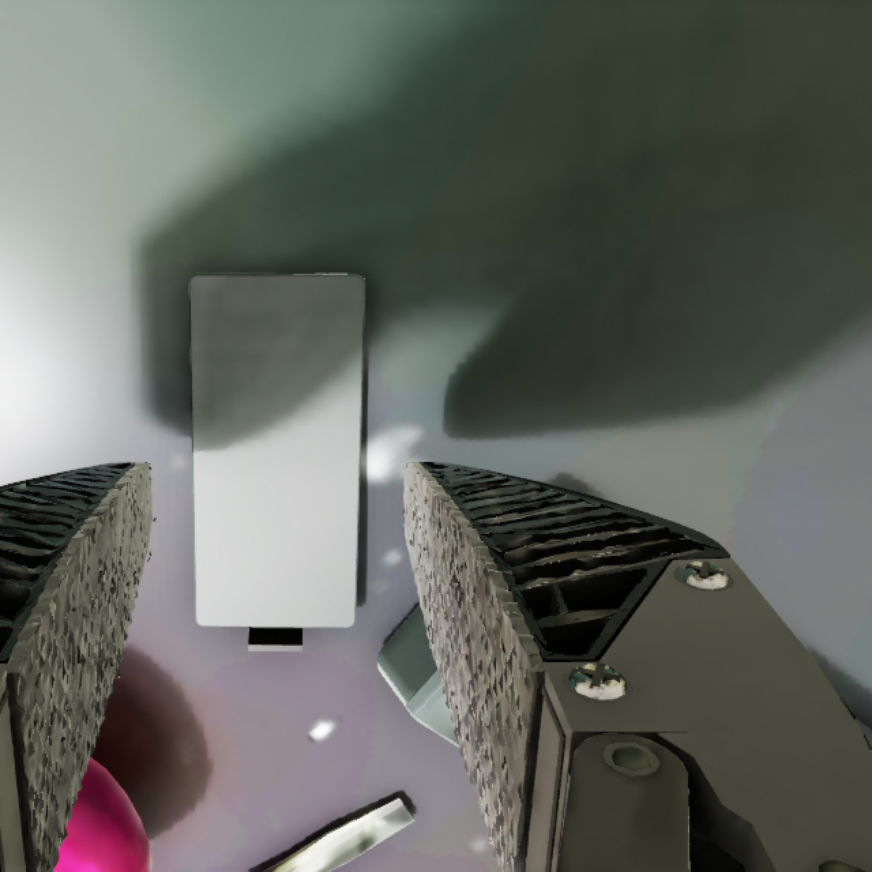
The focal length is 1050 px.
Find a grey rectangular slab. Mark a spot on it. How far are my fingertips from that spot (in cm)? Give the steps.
Where the fingertips would meet: pixel (277, 488), depth ~ 16.0 cm
Grey rectangular slab: pixel (266, 574), depth ~ 18.1 cm
Ahead = object depth - fingertip depth = 18.1 - 16.0 = 2.1 cm
Right of the fingertips ~ -0.2 cm
Down from the fingertips ~ 1.6 cm
Distance = sqrt(ahead**2 + right**2 + down**2) = sqrt(2.1**2 + (-0.2)**2 + 1.6**2) = 2.6 cm
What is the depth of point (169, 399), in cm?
17.6
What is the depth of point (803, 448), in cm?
17.8
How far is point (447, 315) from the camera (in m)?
0.170
